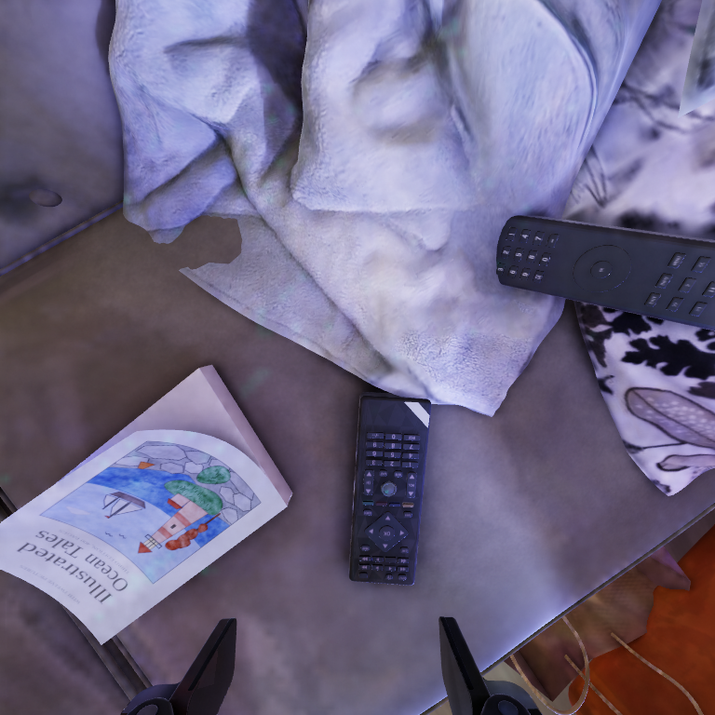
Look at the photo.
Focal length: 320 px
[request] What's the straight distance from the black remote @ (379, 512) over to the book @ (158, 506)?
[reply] 0.167 meters
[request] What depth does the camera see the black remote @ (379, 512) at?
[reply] 0.254 meters
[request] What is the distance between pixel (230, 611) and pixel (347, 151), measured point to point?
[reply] 0.370 meters
